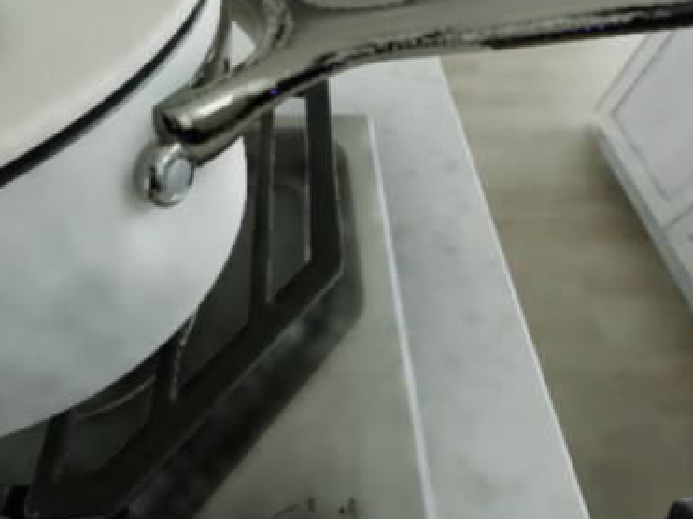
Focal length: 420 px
Report the depth value at the black stove grate at (107,518). Answer in centimeters. Number only.
14.0
depth from camera for the point at (294,378)
Answer in centimeters. Number only.
19.8
which is nearer, the point at (682,495) or the point at (398,195)
point at (398,195)
Quick one: depth of the point at (469,378) in centimeters? Number only.
21.7
the point at (225,450) or the point at (650,241) nearer to camera
point at (225,450)
